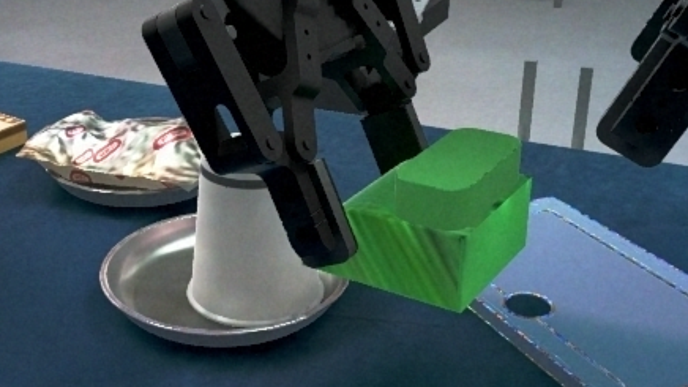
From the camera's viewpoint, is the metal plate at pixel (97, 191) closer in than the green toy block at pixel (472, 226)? No.
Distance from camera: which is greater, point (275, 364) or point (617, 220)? Point (617, 220).
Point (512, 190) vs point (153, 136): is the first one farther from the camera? No.
